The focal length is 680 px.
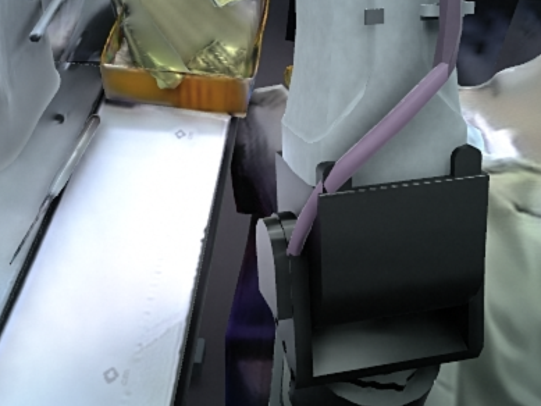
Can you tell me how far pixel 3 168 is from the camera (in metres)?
0.48

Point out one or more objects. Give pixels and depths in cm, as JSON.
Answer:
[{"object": "cardboard box", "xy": [239, 91], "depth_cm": 52.4}]

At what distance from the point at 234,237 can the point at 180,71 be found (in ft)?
3.05

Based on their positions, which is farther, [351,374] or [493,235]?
[493,235]

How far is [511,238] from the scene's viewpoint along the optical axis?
2.212 feet

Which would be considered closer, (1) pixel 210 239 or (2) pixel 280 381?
(2) pixel 280 381

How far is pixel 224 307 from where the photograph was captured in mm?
1307

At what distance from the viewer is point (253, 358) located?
2.196 ft

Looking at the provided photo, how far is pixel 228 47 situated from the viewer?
0.56 metres

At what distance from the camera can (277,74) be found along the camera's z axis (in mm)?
1836

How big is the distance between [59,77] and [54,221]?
162 millimetres

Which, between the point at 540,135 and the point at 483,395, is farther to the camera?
the point at 540,135

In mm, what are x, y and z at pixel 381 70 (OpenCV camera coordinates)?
(39, -46, 239)

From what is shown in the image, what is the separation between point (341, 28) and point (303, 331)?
118 mm

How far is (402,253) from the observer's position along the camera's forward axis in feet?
0.85

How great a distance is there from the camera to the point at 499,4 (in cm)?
149.0

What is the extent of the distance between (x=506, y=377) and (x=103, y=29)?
49.3cm

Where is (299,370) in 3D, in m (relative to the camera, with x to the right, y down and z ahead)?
(0.011, 0.067, 0.279)
